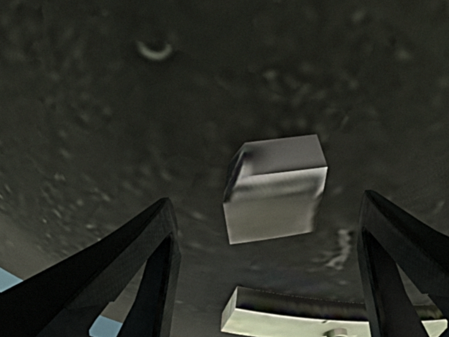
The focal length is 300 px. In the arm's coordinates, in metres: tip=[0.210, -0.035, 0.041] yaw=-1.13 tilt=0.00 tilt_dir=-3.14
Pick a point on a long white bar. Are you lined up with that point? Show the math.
Long white bar: at (333, 325)
Going straight down, the gripper lands at: (264, 176)
Error right in the image ≈ 0.040 m
Error up in the image ≈ -0.113 m
Image right, in the arm's axes = (cos(yaw), sin(yaw)) = (cos(-1.13), sin(-1.13)) = (0.427, -0.904)
Image up, in the arm's axes = (-sin(yaw), cos(yaw)) = (0.904, 0.427)
Move = error right × image right + error up × image up = 0.040 × (0.427, -0.904) + (-0.113) × (0.904, 0.427) = (-0.085, -0.084) m
Goal = tip + move = (0.210, -0.035) + (-0.085, -0.084) = (0.125, -0.119) m
Length of the move = √((-0.085)² + (-0.084)²) = 0.120 m
Lined up (within 0.02 m)? 0.120 ≥ 0.02, so no
